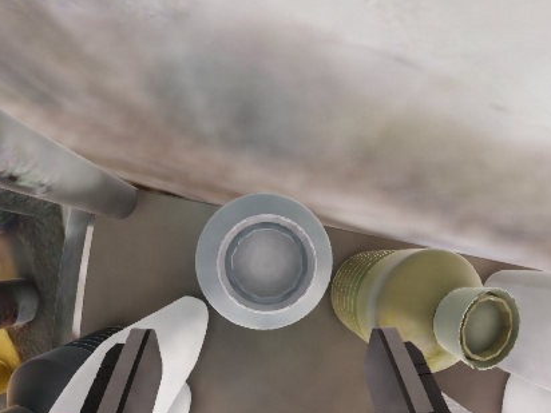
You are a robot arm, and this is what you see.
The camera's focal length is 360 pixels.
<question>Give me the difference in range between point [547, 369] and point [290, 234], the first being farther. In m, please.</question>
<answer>Roughly 0.063 meters</answer>
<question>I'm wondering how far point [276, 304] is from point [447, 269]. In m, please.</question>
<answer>Roughly 0.115 meters</answer>
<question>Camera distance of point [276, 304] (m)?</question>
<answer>Roughly 0.158 meters</answer>
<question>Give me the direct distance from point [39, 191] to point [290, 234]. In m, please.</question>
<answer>Roughly 0.164 meters</answer>
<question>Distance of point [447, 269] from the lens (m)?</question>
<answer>Roughly 0.202 meters</answer>
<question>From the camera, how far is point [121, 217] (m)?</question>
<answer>Roughly 0.347 meters</answer>
